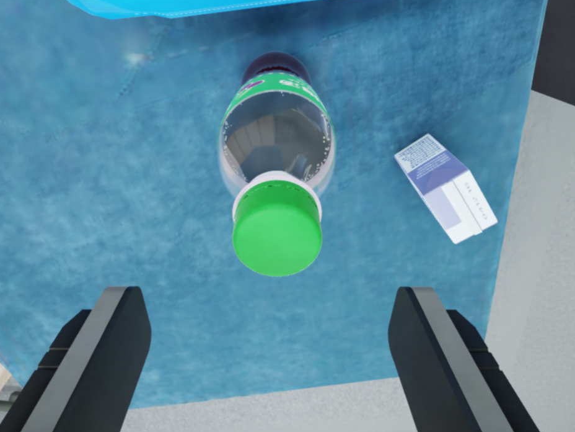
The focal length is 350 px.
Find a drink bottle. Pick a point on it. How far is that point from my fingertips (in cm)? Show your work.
Where the fingertips would meet: pixel (269, 313), depth: about 9.0 cm
Drink bottle: pixel (255, 142), depth: about 14.6 cm
Forward = object depth - fingertip depth = 14.6 - 9.0 = 5.6 cm
Right of the fingertips: about -0.6 cm
Down from the fingertips: about -5.3 cm
Straight-line distance = sqrt(forward^2 + right^2 + down^2) = sqrt(5.6^2 + (-0.6)^2 + (-5.3)^2) = 7.7 cm
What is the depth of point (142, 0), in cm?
19.5
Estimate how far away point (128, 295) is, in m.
0.080
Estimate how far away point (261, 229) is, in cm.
11.0
